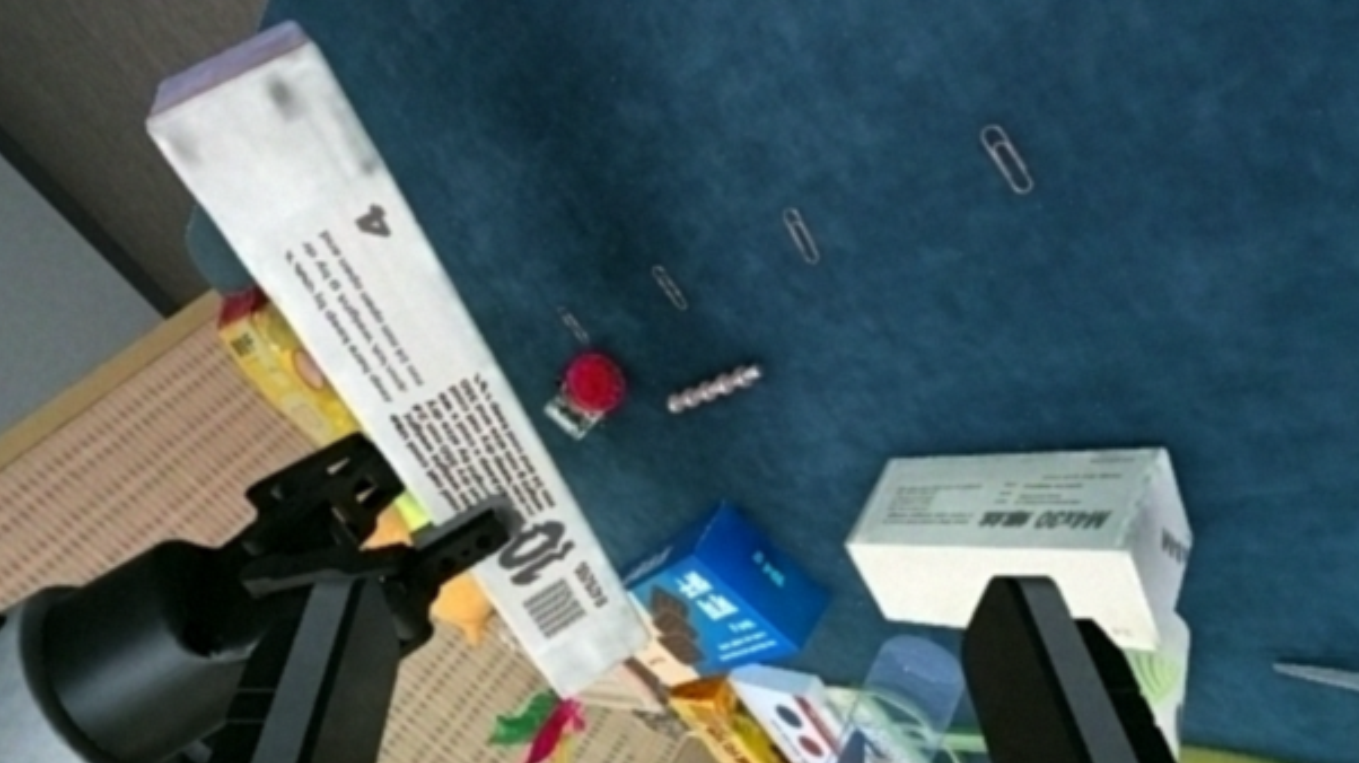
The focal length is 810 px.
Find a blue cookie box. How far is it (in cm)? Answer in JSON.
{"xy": [734, 601], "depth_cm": 53.7}
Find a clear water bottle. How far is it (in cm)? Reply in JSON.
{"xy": [919, 691], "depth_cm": 50.6}
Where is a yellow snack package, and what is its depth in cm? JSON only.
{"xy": [703, 714], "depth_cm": 71.6}
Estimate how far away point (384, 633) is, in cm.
11.7
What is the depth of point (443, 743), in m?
1.07
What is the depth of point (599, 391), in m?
0.50
